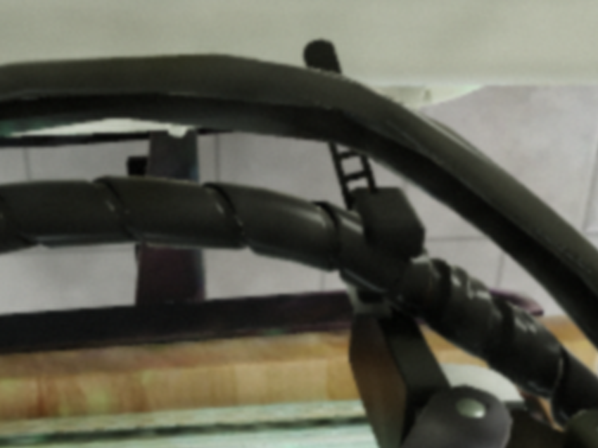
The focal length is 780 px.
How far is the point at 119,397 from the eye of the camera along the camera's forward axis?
52.8 centimetres

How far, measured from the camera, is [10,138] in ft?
3.428

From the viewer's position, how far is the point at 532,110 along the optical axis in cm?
128.4

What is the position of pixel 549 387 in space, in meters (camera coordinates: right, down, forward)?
(0.041, 0.028, 0.142)

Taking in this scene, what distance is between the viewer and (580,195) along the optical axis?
137.1 cm

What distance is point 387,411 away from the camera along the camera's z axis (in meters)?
0.141

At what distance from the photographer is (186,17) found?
0.782ft

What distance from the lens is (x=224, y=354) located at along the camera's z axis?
0.537 metres

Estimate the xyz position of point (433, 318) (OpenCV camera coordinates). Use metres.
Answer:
(0.022, 0.016, 0.141)

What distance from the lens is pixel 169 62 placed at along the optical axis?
0.316 ft

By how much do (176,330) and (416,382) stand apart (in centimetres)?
45.4

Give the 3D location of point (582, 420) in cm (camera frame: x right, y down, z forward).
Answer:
(4.0, 2.8, 12.1)

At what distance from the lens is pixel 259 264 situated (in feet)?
4.437

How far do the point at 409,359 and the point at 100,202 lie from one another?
58mm

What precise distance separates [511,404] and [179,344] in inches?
17.11

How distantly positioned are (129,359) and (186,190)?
0.425 meters
